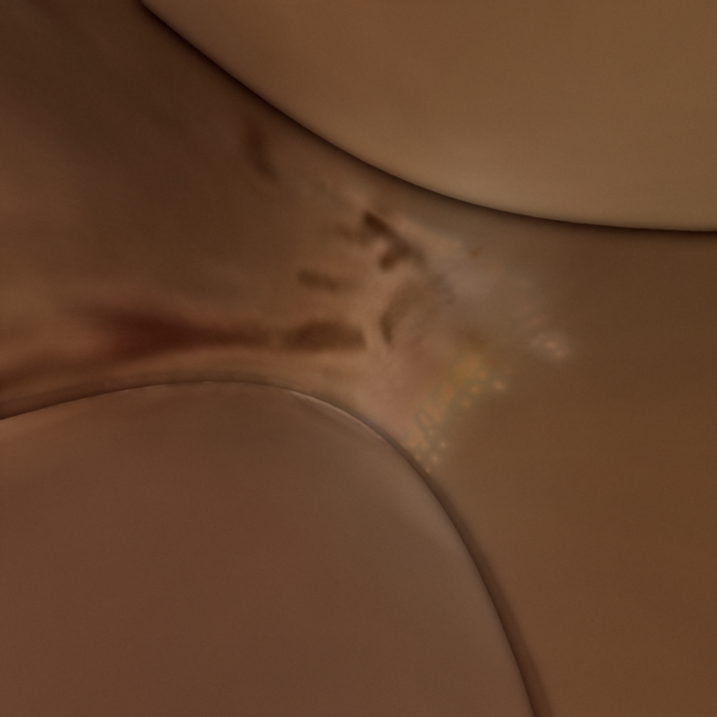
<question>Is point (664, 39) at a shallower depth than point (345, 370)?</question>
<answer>Yep</answer>
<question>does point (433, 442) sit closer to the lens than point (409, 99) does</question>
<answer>Nope</answer>
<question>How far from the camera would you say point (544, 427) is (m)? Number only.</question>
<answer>0.042</answer>
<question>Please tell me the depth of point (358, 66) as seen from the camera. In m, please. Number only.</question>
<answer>0.029</answer>
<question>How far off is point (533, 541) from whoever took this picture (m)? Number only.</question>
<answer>0.038</answer>
